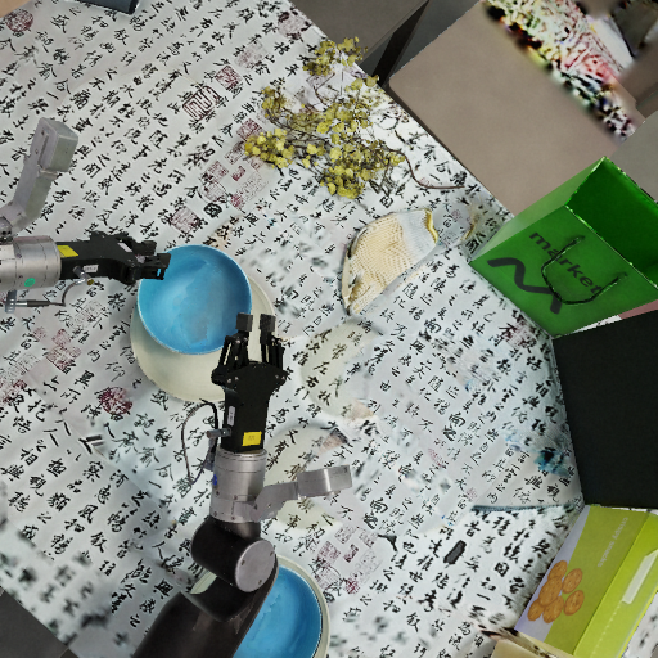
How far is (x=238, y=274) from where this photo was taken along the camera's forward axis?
38.76 inches

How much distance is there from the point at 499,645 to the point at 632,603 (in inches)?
8.04

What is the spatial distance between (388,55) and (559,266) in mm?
1086

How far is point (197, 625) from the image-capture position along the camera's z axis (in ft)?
2.463

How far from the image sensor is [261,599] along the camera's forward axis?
2.623 ft

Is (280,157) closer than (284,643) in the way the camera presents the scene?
No

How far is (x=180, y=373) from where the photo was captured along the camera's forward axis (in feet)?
3.256

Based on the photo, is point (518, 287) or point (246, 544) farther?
point (518, 287)

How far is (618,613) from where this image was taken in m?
0.882

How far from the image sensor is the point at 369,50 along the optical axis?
143.7cm

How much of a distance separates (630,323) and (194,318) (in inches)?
23.34

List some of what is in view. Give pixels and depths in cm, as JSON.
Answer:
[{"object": "yellow flower branches", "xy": [267, 103], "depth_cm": 108.6}, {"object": "green paper bag", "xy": [586, 247], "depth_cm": 89.7}, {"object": "white yellow work glove", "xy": [383, 240], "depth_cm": 107.9}]

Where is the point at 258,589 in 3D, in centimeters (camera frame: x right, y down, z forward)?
(-7.8, 29.0, 79.6)

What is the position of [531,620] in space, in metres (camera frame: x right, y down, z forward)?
(0.285, 0.410, 1.006)

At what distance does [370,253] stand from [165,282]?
303 millimetres

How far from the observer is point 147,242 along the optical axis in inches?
35.16

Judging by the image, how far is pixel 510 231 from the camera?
102.2cm

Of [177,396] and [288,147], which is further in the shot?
[288,147]
